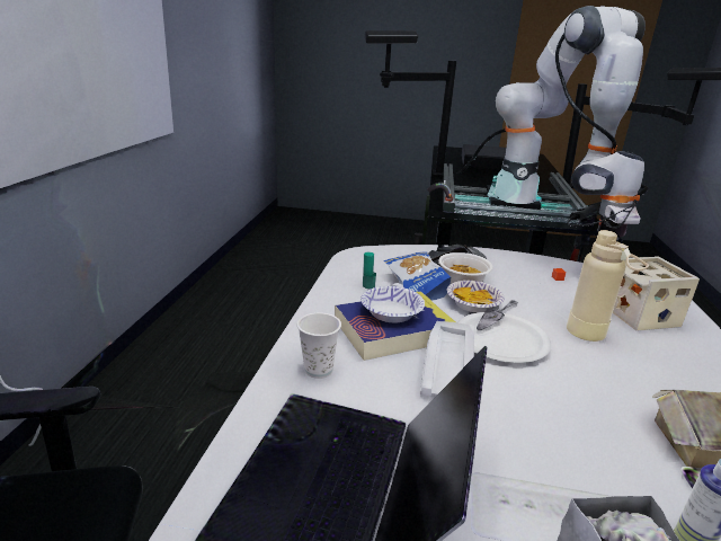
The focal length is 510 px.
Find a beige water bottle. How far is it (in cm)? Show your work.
Location: (593, 307)
Endpoints: (583, 339), (606, 259)
Apparent span = √((606 - 583)² + (339 - 259)²) = 83 px
True span ≈ 20.7 cm
Depth = focal length × true span / apparent span = 510 × 20.7 / 83 = 127.2 cm
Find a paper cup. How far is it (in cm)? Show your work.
Location: (323, 328)
Endpoints: (309, 376), (321, 312)
Apparent span = √((321 - 309)² + (376 - 312)²) = 65 px
True span ≈ 13.3 cm
Depth = focal length × true span / apparent span = 510 × 13.3 / 65 = 104.4 cm
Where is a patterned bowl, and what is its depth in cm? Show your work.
Location: (469, 307)
Endpoints: (450, 296), (504, 296)
Apparent span = 504 - 450 = 54 px
True span ≈ 14.6 cm
Depth = focal length × true span / apparent span = 510 × 14.6 / 54 = 137.9 cm
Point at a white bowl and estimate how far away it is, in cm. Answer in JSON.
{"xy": [475, 260], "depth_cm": 152.7}
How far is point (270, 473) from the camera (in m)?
0.80
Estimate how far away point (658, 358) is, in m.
1.18
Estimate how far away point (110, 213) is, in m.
2.18
